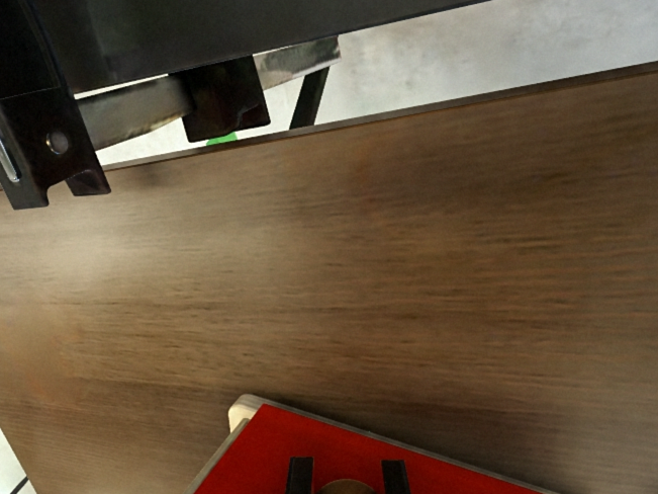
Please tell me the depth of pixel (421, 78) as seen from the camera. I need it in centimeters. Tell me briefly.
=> Approximately 87 cm.
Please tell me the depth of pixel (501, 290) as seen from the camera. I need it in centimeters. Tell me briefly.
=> Approximately 18 cm.
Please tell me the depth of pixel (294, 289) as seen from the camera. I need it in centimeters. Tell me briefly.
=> Approximately 21 cm.
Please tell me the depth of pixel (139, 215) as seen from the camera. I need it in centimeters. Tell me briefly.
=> Approximately 23 cm.
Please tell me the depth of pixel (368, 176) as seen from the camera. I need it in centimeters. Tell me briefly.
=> Approximately 18 cm.
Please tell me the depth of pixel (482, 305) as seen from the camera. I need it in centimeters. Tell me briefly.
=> Approximately 18 cm.
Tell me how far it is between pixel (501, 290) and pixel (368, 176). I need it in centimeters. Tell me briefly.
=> approx 6 cm
